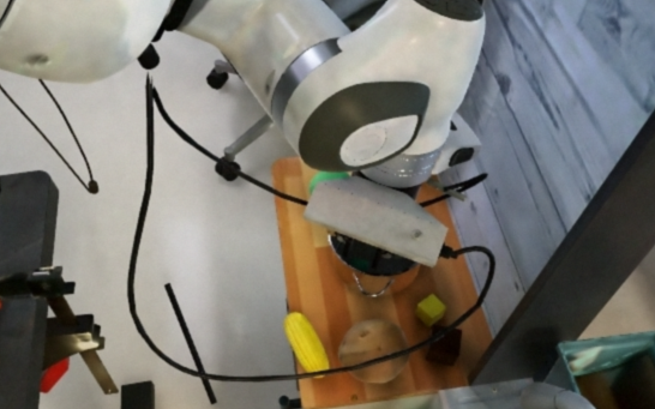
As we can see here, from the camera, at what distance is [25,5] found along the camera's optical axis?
0.231 m

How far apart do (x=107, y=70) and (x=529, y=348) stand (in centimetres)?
48.3

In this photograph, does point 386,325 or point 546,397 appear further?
point 386,325

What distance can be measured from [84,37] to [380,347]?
0.453 meters

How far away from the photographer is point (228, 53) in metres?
0.474

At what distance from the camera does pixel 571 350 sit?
493 millimetres

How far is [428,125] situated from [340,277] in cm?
29.5

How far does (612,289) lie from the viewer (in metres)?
0.486

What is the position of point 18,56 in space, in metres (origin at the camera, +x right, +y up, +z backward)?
(-0.137, 0.064, -0.251)

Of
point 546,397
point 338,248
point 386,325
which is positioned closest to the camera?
point 546,397

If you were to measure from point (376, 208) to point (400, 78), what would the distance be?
13.6cm

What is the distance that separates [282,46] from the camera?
438 millimetres

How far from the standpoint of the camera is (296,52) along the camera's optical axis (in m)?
0.430

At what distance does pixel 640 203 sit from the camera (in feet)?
1.266

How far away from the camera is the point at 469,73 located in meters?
0.463

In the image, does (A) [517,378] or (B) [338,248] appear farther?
(B) [338,248]

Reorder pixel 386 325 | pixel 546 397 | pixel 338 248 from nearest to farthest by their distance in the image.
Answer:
pixel 546 397 → pixel 386 325 → pixel 338 248

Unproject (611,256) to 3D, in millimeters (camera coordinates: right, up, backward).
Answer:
(226, -43, -438)

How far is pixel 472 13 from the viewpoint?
0.427m

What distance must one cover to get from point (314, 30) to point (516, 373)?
0.441 m

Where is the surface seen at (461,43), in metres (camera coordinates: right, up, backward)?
(0.100, 0.118, -0.430)

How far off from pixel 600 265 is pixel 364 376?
27.4 cm
